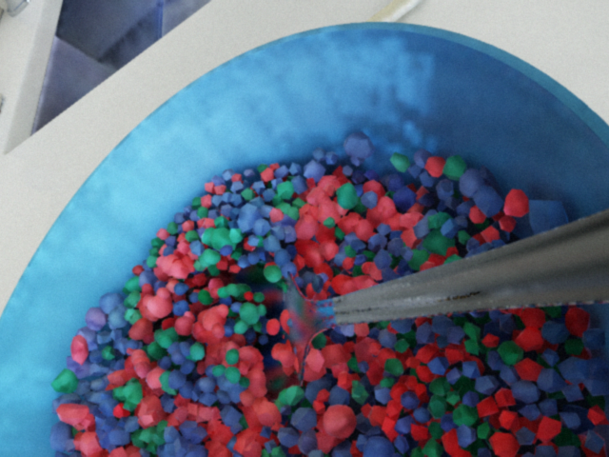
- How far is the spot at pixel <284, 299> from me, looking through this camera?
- ~141 millimetres.
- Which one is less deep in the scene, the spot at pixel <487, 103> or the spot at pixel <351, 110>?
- The spot at pixel <487, 103>.
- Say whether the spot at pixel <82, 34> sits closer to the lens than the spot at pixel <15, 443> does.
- No.
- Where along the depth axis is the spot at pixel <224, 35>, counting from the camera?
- ~283 millimetres.
